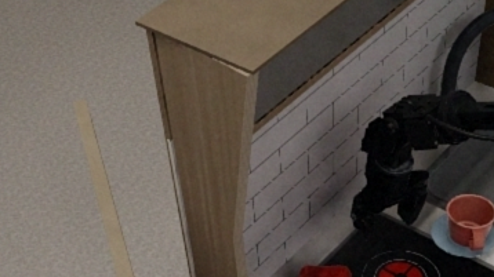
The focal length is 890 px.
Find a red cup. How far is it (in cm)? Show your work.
Location: (472, 212)
Endpoints: (458, 244), (477, 195)
Apparent span = √((477 - 458)² + (244 - 195)²) = 53 px
Actual span ≈ 6.4 cm
Depth = focal length · actual span / apparent span = 890 · 6.4 / 53 = 107.5 cm
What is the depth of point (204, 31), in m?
0.710
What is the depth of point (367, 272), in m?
1.066
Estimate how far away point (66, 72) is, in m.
2.421
